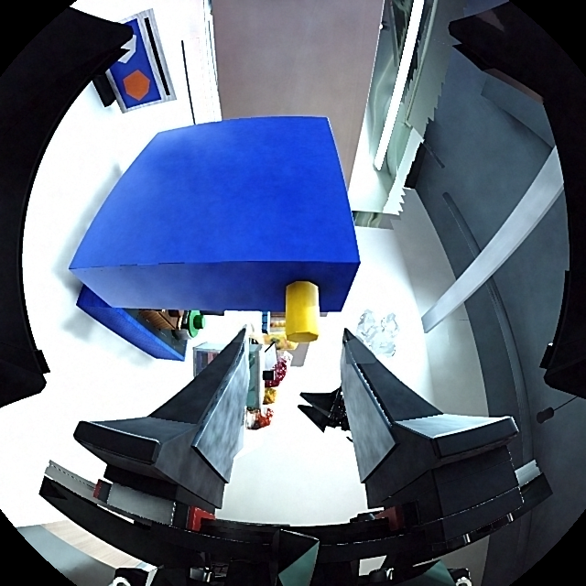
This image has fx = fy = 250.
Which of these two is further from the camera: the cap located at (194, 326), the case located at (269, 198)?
the cap
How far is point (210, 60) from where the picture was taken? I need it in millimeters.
351 mm
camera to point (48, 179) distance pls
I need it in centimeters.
10.7 cm
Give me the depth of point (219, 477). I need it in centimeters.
7.0 cm
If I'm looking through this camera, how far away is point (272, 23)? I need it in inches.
10.9 in
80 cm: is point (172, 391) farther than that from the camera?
no
